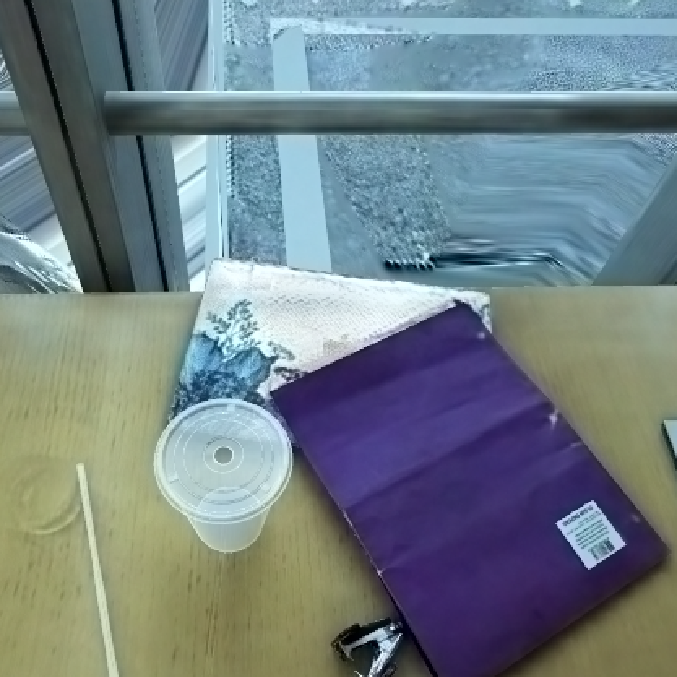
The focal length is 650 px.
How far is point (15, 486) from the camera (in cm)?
57.2
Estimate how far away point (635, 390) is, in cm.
64.6
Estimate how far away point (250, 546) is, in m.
0.547
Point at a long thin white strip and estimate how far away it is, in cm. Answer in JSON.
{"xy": [88, 513], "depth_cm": 55.2}
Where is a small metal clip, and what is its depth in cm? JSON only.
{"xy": [351, 637], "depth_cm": 48.7}
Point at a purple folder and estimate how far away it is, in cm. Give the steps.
Pixel: (439, 492)
Edge pixels: (391, 334), (560, 629)
Apparent span = sqrt((560 - 391)**2 + (629 - 334)**2) = 340 px
Physical span ~ 29.2 cm
Depth = focal length * physical span / apparent span = 650 * 29.2 / 340 = 55.8 cm
